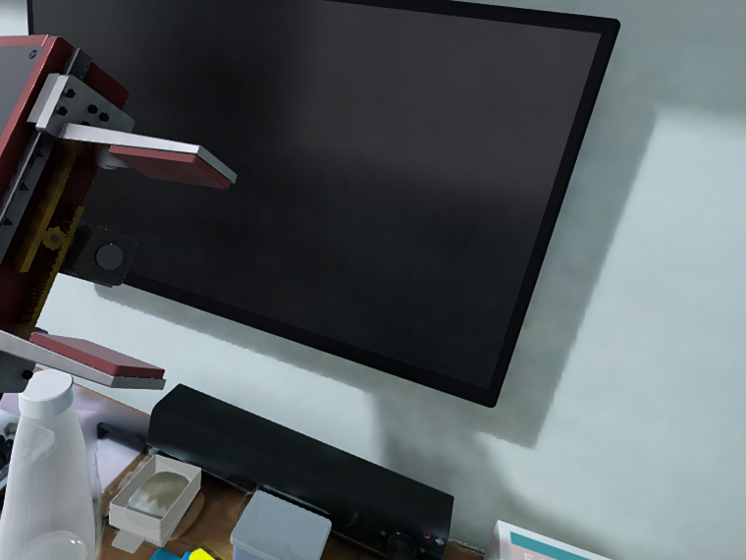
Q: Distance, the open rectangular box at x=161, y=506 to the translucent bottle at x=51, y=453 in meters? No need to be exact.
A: That's roughly 0.14 m.
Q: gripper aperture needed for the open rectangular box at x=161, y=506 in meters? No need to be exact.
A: About 0.06 m across.
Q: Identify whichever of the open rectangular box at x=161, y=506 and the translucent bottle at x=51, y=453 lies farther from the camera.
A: the open rectangular box
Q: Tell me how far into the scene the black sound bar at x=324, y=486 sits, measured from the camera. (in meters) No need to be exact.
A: Somewhere near 0.43 m.
